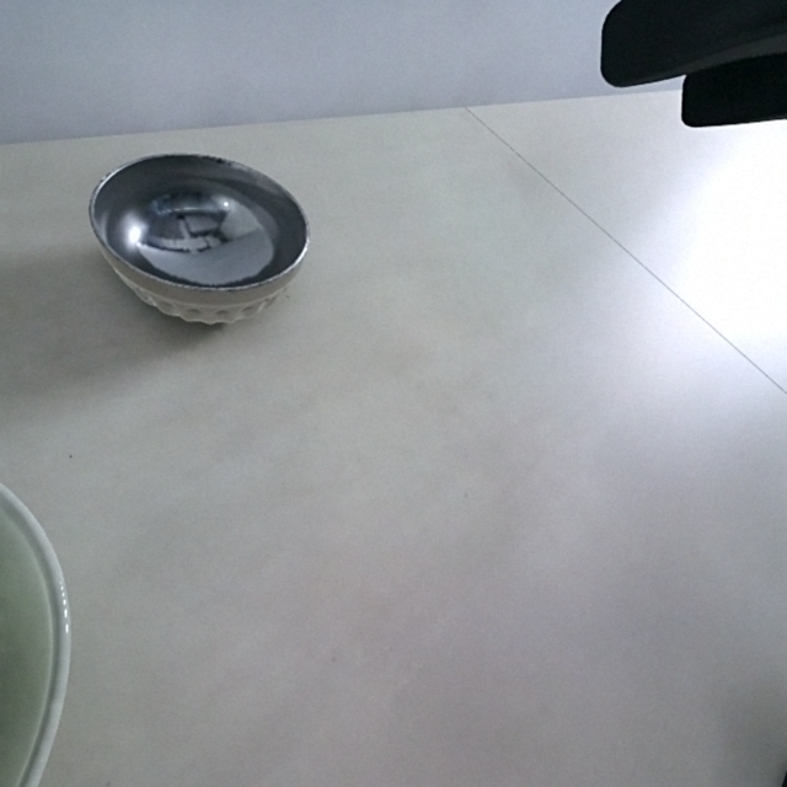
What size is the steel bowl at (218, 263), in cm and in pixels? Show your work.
Physical size ≈ 13.6 cm
Edges: (90, 200), (299, 270)
Apparent size = √((299 − 90)² + (270 − 200)²) = 220 px
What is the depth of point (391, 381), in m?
0.366
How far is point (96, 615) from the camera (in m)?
0.230
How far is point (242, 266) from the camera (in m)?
0.370
